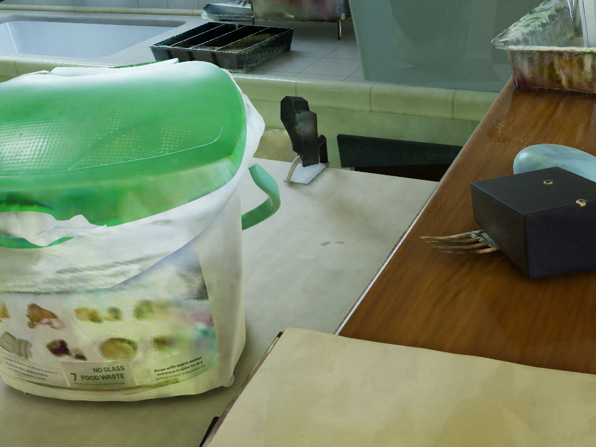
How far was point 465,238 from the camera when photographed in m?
0.46

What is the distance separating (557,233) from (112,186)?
0.28 metres

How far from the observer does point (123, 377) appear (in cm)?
56.1

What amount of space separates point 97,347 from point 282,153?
3.032 feet

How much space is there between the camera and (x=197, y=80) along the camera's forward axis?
542 millimetres

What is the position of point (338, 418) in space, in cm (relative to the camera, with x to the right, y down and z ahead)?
(1.9, 9.0, 32.3)

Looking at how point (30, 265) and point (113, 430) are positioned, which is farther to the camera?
point (113, 430)

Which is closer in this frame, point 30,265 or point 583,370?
point 583,370

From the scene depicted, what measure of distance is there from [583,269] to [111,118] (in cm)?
32.6

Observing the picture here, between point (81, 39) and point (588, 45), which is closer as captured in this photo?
point (588, 45)

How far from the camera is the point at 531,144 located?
570 millimetres

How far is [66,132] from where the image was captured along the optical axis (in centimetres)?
48.5

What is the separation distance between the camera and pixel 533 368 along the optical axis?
0.34 meters

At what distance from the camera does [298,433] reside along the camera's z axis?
0.32m

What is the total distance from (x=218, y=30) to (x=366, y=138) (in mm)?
513

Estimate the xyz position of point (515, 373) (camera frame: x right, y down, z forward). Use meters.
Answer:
(0.104, 0.072, 0.334)

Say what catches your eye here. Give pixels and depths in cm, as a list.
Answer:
- fork (479, 234): 44.8 cm
- green-lidded white bin (85, 145): 47.7 cm
- small black box (518, 216): 38.7 cm

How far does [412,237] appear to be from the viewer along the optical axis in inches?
18.20
